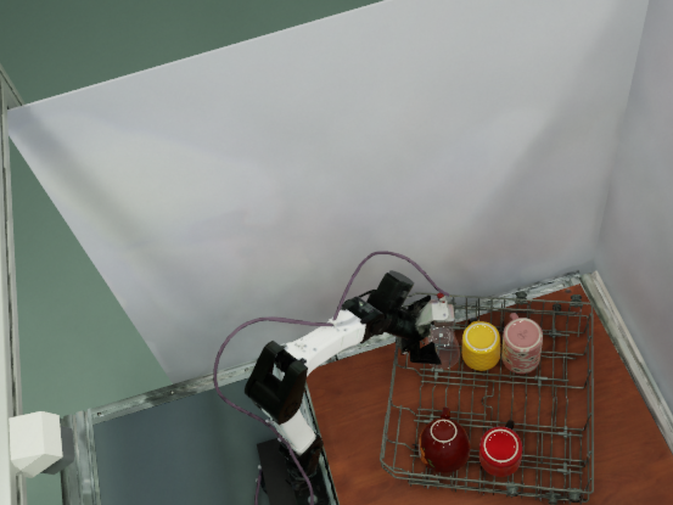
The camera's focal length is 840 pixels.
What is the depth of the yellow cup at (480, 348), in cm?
198.2
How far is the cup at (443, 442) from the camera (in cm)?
178.9
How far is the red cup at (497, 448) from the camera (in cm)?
168.0
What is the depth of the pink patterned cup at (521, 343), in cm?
178.8
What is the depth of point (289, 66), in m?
1.342
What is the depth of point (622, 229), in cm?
182.1
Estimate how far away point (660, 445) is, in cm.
177.8
